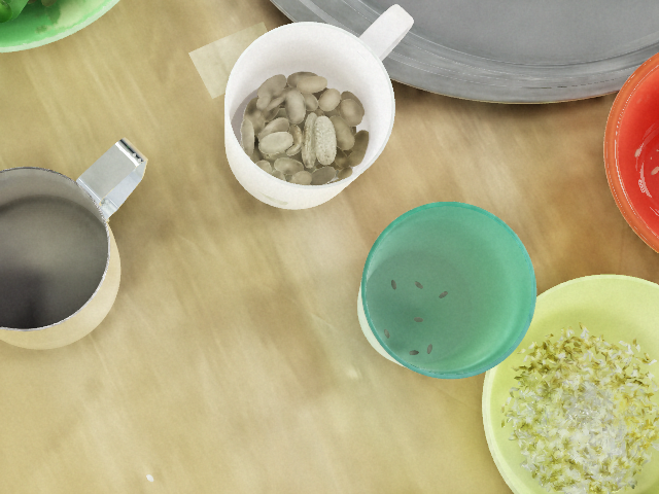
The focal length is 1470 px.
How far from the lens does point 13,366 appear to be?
0.680m

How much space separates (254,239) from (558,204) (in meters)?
0.150

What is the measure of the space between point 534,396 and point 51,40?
278 millimetres

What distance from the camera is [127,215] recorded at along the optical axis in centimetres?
69.5

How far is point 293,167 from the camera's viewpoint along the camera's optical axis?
0.672 metres

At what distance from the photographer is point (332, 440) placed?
69.2 cm

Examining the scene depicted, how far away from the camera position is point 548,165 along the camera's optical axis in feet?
2.369

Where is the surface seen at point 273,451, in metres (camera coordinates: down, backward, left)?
(0.096, -0.688, 0.026)

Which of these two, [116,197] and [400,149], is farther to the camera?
[400,149]

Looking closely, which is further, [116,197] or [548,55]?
[548,55]

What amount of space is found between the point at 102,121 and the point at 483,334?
8.10 inches

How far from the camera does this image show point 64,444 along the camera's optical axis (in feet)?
2.224

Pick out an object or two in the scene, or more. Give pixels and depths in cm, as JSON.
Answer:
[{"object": "rice", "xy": [623, 417], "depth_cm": 70.2}, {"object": "yellow-green bowl", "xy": [638, 304], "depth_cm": 69.0}, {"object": "peanuts", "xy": [258, 122], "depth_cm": 67.3}, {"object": "metal pitcher", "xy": [67, 249], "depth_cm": 68.8}, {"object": "green cup", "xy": [432, 276], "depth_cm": 70.5}]

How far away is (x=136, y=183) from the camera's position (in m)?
0.661

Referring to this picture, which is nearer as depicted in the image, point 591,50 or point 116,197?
point 116,197

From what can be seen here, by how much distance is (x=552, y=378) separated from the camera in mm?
703

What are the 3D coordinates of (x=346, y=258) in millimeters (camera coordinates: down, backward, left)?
(6, -704, -8)

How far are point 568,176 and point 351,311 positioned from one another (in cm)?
12.7
